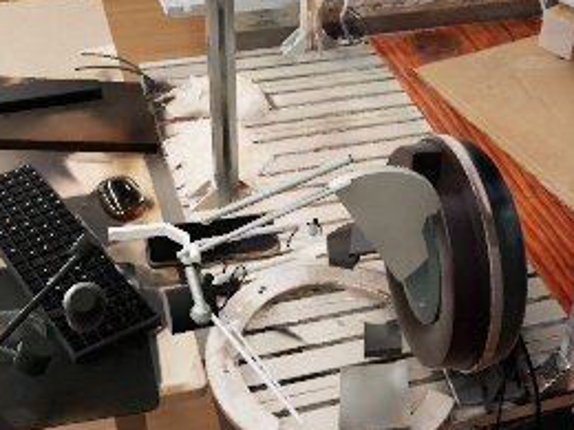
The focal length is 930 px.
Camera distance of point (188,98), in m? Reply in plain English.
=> From the lens, point (188,98) is about 1.41 meters away.
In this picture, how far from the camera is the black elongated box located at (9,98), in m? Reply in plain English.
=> Judging by eye, the black elongated box located at (9,98) is 1.39 meters from the camera.
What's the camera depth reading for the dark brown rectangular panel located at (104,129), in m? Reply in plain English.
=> The z-distance from the camera to the dark brown rectangular panel located at (104,129) is 1.37 meters.
